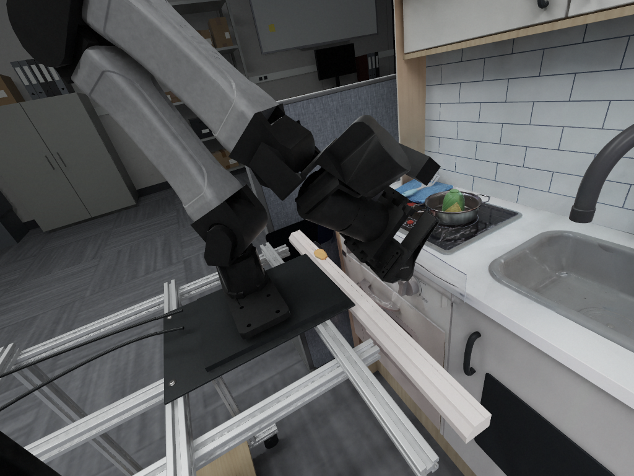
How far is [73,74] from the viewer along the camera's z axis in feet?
0.986

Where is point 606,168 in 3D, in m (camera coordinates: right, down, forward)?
(0.325, -0.078, 0.320)

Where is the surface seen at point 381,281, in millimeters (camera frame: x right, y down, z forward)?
(139, 94, 612)

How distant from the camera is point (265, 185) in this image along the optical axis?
11.88 inches

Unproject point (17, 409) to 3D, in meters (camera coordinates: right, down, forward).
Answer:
(-1.199, 0.688, 1.142)

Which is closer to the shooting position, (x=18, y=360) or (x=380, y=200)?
(x=380, y=200)

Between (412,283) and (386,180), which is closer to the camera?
(386,180)

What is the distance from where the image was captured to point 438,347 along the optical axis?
0.507m

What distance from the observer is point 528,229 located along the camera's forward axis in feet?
1.590

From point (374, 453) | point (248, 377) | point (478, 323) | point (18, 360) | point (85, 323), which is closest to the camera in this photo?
point (478, 323)

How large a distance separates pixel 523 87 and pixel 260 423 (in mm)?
638

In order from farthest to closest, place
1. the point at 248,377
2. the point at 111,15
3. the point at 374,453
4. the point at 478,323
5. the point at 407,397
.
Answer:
the point at 248,377
the point at 407,397
the point at 374,453
the point at 478,323
the point at 111,15

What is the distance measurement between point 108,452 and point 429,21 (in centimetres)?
107.8

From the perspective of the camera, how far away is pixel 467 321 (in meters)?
0.419

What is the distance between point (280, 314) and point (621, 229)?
531 millimetres

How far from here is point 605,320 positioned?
0.384m

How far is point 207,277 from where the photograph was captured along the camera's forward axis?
0.571 m

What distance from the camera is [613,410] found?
0.918 ft

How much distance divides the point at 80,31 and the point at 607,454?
685 millimetres

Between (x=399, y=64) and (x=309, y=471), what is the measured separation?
1047 mm

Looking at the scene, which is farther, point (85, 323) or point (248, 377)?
point (85, 323)

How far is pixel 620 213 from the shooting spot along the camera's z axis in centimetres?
43.2

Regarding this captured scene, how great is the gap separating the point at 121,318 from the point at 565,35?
2.756 feet
